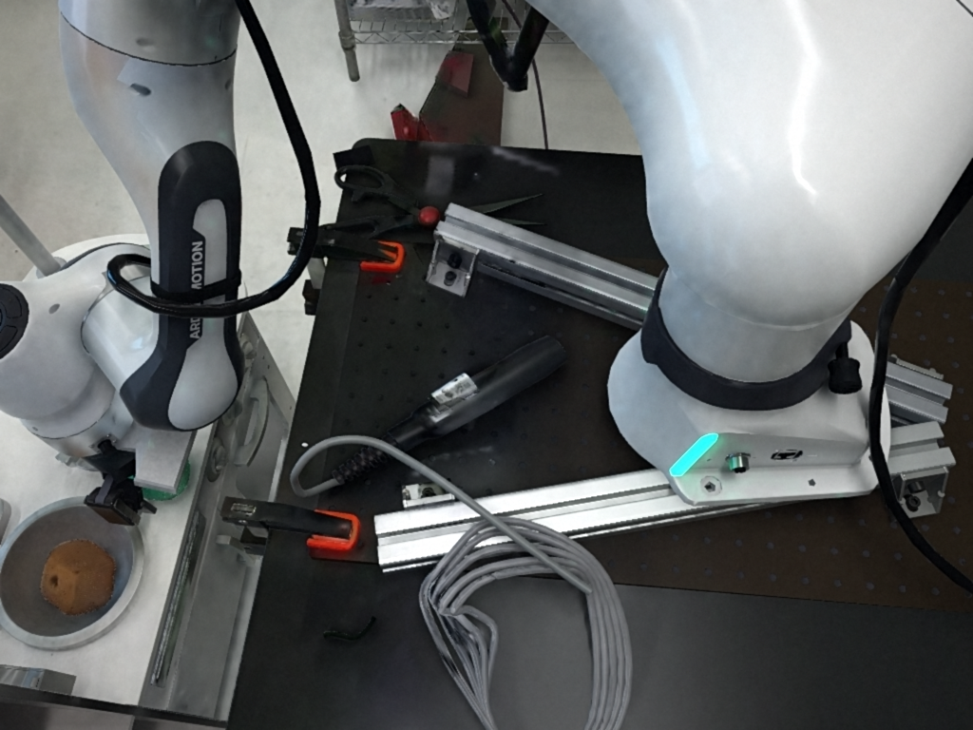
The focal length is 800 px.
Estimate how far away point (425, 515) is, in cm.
61.1
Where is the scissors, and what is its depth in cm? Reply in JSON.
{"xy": [425, 219], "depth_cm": 77.7}
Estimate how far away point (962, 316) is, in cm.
73.8
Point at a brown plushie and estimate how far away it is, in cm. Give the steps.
Pixel: (75, 564)
Endpoints: (69, 614), (88, 540)
Size in pixels = sqrt((88 - 69)**2 + (614 - 540)**2) = 76 px
Real size ~ 8.1 cm
Distance from the camera = focal length * real size / size in pixels = 800 * 8.1 / 76 = 85.3 cm
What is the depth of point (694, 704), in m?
0.595
